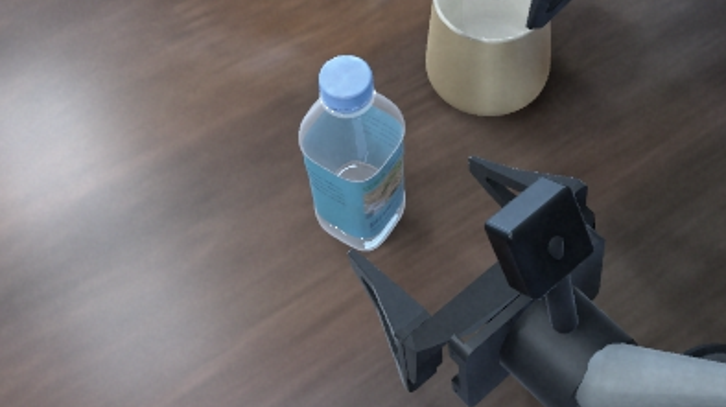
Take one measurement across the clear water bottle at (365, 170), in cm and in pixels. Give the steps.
Actual span ≈ 6.1 cm
Edges: (308, 170), (403, 170)
Apparent span = 403 − 308 = 95 px
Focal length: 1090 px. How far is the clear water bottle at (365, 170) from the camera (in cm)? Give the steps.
Distance = focal length × actual span / apparent span = 1090 × 6.1 / 95 = 70.0 cm
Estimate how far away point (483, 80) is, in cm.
76.6
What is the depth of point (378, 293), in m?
0.577
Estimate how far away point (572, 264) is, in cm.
51.7
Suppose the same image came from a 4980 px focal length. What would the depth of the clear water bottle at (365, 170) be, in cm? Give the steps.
Distance = focal length × actual span / apparent span = 4980 × 6.1 / 95 = 319.8 cm
